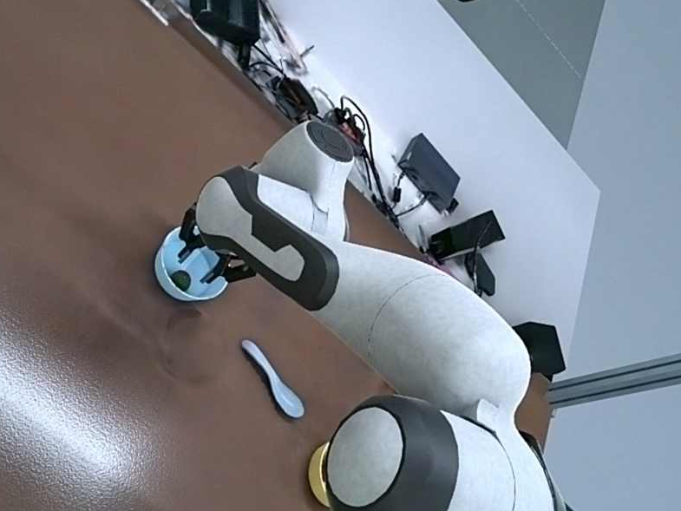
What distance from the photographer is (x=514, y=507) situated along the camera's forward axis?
520mm

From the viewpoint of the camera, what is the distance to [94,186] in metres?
1.082

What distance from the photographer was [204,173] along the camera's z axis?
1.226 m

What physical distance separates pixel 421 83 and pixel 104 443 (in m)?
1.160

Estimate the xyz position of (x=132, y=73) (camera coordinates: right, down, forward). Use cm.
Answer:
(-34.9, -30.6, 119.5)

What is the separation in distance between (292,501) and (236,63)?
78.9cm

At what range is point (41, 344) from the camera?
3.133 feet

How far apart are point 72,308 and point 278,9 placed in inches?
32.18

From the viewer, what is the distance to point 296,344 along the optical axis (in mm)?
1236

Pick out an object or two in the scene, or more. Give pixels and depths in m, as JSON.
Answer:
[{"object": "light blue spoon", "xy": [277, 386], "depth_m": 1.173}, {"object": "small computer", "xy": [419, 165], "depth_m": 1.595}]

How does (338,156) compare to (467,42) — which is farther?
(467,42)

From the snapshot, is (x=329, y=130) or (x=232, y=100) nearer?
(x=329, y=130)

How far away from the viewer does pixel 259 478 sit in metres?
1.107

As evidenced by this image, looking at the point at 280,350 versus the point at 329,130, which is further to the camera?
the point at 280,350

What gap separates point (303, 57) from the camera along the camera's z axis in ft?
4.958

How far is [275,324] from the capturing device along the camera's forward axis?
1.221 metres

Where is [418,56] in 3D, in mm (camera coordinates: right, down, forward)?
(193, -494, 1796)

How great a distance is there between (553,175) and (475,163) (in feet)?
1.130
